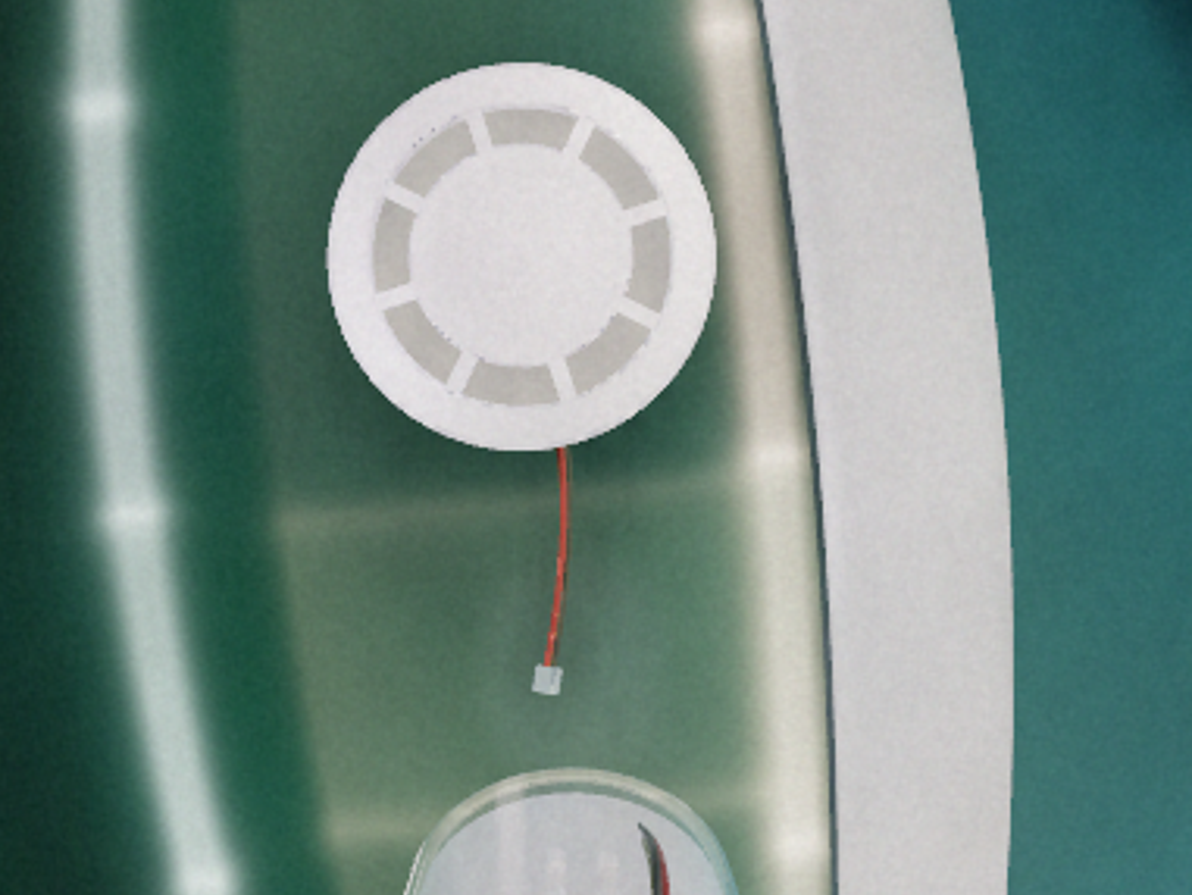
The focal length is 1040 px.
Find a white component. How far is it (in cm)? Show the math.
Location: (502, 236)
Opposite edges: (332, 292), (637, 412)
Size in pixels = √((637 - 332)² + (412 - 292)²) = 328 px
True size ≈ 4.8 cm
Depth = focal length · true size / size in pixels = 1040 · 4.8 / 328 = 15.2 cm
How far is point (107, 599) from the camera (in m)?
0.207
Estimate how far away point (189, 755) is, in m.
0.206
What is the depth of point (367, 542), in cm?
20.7
